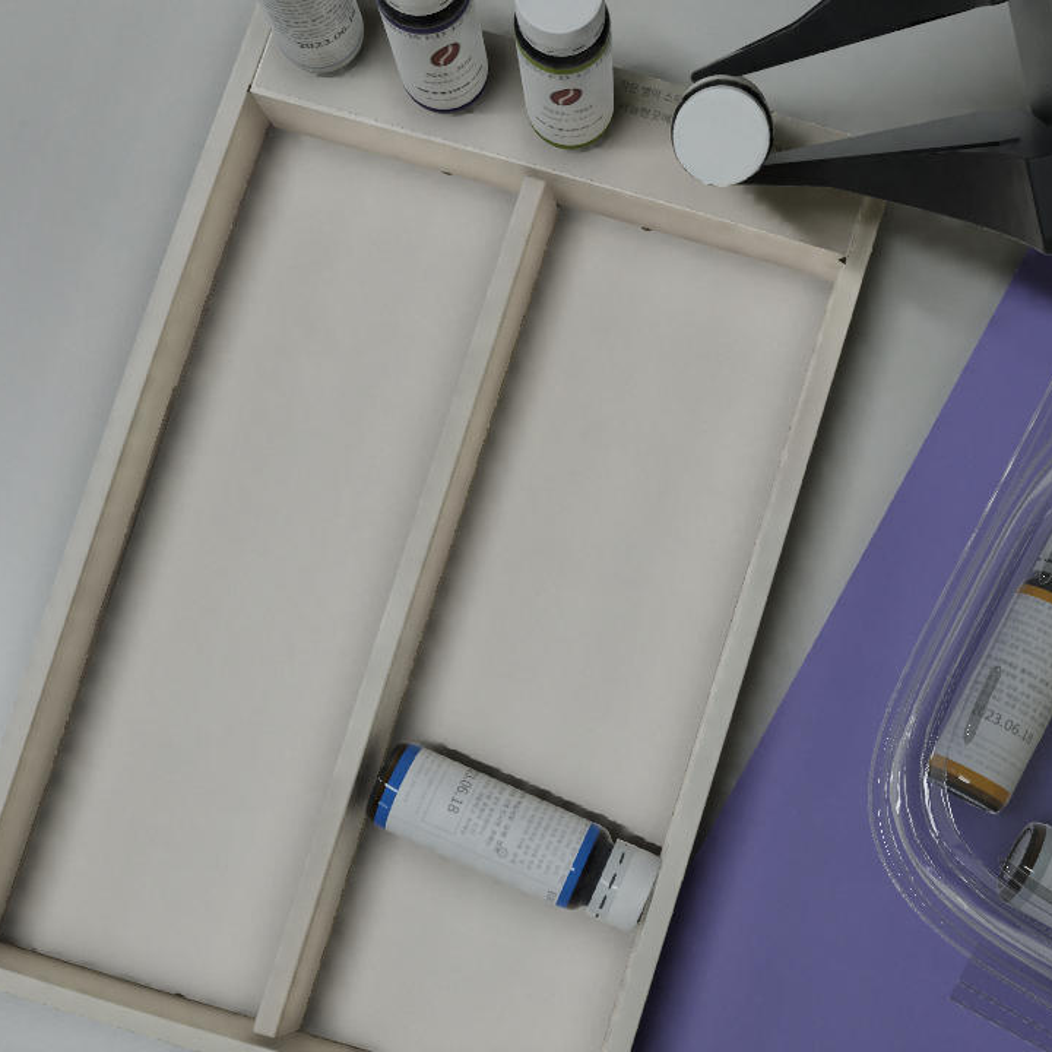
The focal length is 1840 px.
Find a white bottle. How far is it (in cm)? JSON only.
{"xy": [433, 785], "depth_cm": 48.0}
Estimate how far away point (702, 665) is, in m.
0.51
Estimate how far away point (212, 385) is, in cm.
51.9
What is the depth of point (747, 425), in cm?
52.2
